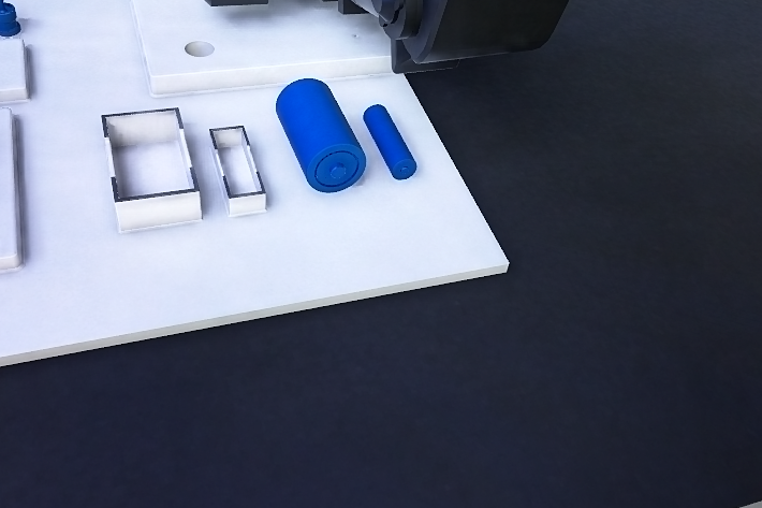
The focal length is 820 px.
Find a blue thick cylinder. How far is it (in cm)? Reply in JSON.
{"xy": [326, 157], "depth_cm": 41.0}
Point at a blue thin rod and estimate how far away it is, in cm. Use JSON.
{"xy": [399, 154], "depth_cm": 43.6}
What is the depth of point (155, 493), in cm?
31.2
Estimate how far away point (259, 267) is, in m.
0.388
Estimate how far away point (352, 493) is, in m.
0.323
